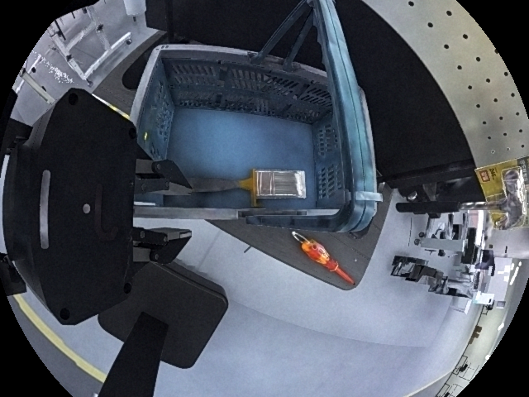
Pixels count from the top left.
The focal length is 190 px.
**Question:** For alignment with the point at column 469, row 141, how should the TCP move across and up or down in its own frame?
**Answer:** Right by 375 millimeters, then up by 94 millimeters

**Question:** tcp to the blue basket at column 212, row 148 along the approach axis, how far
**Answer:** 145 millimeters

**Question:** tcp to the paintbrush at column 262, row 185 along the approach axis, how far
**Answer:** 163 millimeters

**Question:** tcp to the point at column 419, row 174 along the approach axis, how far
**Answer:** 163 millimeters

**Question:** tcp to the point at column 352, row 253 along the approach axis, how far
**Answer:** 266 millimeters

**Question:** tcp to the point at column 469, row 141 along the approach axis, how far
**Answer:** 16 millimeters

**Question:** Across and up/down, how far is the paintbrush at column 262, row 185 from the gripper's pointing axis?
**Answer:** Right by 61 millimeters, then up by 46 millimeters

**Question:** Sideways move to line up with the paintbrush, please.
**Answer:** Right by 61 millimeters

